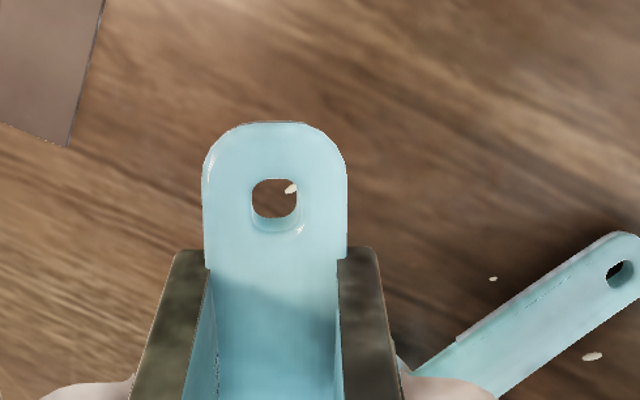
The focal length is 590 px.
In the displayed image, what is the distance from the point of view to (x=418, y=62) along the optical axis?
0.497 feet

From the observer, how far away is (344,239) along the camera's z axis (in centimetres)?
8.9

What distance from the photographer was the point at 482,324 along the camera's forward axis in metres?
0.161

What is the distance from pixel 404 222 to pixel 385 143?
25mm

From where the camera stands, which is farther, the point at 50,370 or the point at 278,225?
the point at 50,370

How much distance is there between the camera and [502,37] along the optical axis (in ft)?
0.484

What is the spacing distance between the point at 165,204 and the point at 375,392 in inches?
4.79

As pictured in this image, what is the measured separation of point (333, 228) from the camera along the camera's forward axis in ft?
0.288

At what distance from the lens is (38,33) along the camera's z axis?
0.151 meters

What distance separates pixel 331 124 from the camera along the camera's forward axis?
0.160m

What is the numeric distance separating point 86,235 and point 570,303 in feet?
0.469

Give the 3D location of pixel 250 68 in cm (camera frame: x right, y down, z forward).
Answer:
(-1.8, -3.5, 15.5)

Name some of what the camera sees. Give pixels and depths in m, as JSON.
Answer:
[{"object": "blue ladle", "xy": [527, 341], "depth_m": 0.163}]

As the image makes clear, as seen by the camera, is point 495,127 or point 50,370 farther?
point 50,370

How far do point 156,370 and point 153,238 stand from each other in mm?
115

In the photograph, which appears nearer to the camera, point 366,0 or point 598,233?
point 366,0

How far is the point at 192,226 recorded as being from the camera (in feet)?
0.581

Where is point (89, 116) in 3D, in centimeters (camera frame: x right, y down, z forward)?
(-6.5, -2.3, 16.3)
